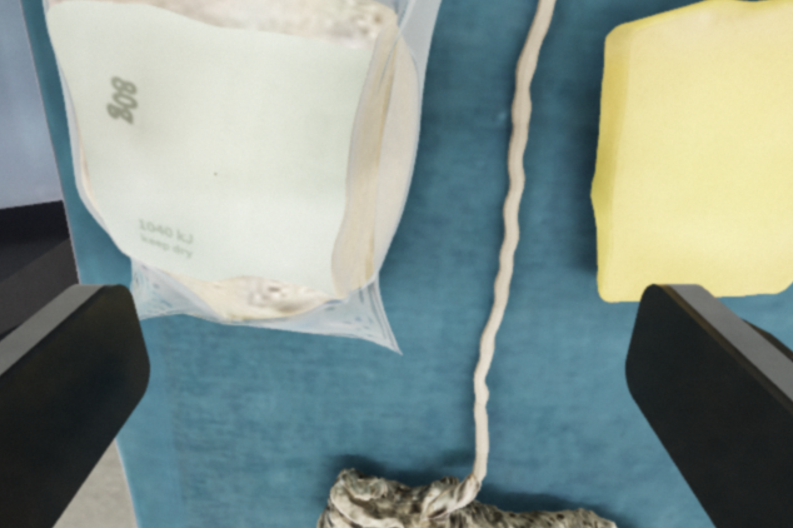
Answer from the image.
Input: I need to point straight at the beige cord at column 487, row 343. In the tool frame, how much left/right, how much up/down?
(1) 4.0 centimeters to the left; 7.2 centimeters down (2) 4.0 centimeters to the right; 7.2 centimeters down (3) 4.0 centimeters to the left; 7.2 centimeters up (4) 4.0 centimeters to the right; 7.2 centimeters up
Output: 2
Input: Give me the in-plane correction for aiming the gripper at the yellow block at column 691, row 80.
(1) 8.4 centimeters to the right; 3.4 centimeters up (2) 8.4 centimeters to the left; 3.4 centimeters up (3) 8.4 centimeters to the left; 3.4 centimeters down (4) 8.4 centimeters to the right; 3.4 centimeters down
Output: 1
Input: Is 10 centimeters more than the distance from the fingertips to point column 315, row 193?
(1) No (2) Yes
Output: 2
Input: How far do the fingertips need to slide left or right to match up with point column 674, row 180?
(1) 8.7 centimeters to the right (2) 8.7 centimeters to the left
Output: 1
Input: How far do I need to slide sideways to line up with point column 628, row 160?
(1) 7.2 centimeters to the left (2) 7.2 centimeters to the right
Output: 2
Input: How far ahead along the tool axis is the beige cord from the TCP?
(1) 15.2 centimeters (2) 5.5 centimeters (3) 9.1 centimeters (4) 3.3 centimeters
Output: 3
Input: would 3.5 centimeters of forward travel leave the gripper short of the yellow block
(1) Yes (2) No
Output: 1
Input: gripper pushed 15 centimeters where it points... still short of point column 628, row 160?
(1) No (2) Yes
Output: 1
